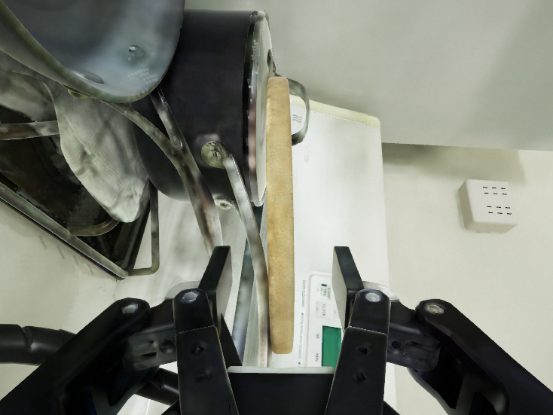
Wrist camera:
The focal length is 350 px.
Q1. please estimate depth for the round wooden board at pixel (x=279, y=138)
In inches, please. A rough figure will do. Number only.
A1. 6

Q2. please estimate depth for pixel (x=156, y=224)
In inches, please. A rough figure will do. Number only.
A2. 13

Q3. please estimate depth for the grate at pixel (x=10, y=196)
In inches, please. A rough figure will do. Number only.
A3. 8

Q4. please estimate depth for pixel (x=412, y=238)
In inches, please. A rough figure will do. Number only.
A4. 25

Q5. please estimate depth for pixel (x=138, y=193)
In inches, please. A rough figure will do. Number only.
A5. 11

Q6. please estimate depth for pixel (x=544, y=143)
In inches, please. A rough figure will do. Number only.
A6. 22

